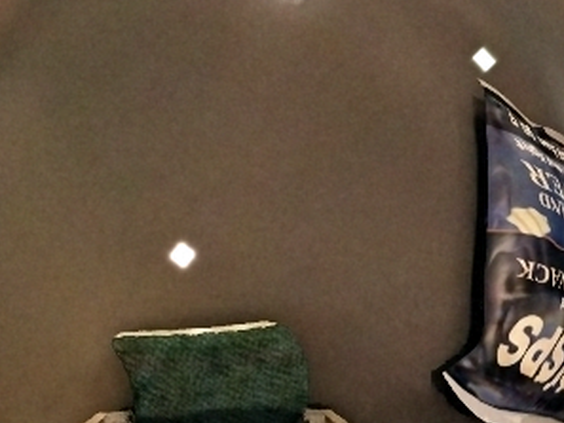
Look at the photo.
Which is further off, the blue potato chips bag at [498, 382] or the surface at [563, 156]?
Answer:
the surface at [563, 156]
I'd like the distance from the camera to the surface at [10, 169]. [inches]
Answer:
6.0 in
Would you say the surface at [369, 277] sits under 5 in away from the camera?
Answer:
nope
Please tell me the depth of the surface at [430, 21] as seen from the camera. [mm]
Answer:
237 mm
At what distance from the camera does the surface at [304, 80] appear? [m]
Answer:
0.196 m
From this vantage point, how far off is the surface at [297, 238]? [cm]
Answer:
17.0 cm
